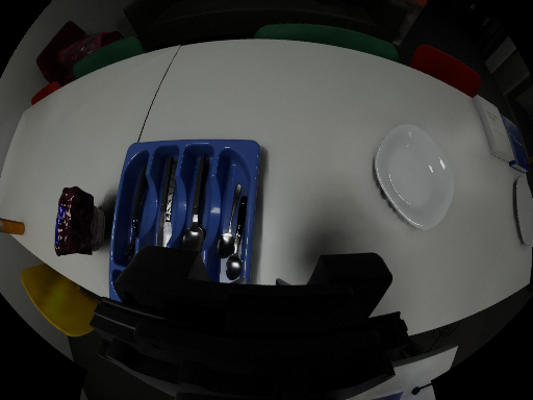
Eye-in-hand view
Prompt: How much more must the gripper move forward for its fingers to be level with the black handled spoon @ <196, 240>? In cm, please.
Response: 16.1

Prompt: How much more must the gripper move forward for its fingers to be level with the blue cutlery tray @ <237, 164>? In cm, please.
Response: 25.3

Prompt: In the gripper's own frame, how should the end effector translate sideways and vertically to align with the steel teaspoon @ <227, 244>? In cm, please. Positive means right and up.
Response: -6.4, -9.4

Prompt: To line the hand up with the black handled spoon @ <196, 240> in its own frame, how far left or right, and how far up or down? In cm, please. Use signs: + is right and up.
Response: -12.1, -8.7

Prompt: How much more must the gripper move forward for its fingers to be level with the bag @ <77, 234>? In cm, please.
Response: 8.6

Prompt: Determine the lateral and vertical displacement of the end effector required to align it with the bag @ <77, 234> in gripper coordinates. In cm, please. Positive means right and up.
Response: -34.4, -4.1

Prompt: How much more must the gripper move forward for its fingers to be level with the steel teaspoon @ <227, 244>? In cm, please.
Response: 16.2

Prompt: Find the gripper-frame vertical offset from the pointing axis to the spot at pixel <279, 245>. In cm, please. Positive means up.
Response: -9.7

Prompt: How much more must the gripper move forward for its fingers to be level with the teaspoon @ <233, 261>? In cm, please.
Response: 14.3

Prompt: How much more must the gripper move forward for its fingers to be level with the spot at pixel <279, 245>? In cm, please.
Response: 16.3

